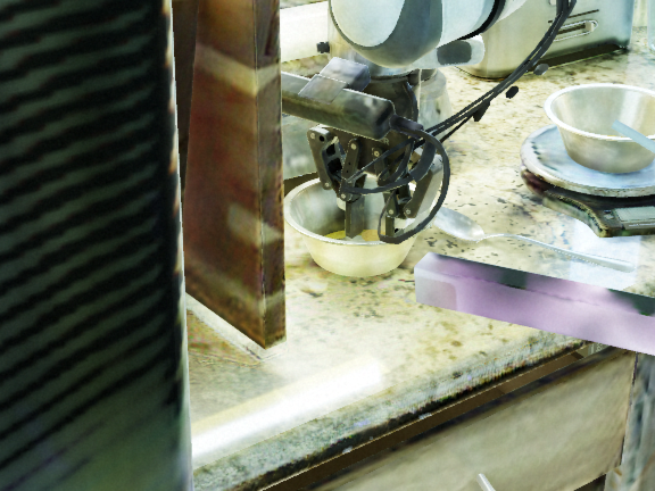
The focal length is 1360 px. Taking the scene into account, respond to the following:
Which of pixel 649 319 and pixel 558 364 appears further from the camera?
pixel 558 364

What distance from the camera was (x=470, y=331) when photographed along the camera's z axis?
1.132m

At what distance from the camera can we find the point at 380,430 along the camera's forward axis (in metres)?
1.048

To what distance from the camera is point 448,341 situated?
1.118 meters

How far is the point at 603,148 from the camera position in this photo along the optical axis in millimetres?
1295

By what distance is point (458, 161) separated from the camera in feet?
4.654

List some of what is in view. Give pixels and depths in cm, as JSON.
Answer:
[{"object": "silver spoon", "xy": [445, 215], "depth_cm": 128.5}]

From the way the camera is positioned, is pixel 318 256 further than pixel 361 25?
Yes

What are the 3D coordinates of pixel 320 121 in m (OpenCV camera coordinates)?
(-0.006, -0.101, 1.104)

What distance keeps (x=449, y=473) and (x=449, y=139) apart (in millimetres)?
458

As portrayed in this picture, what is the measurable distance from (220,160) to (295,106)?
0.111m

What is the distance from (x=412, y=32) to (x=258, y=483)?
1.132 feet

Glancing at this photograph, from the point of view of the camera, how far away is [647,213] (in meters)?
1.287

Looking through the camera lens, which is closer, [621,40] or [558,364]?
[558,364]

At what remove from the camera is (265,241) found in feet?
3.350

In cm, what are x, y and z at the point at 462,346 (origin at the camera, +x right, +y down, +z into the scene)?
(11.0, 8.3, 111.2)

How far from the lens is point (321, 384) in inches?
41.86

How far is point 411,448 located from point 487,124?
0.521m
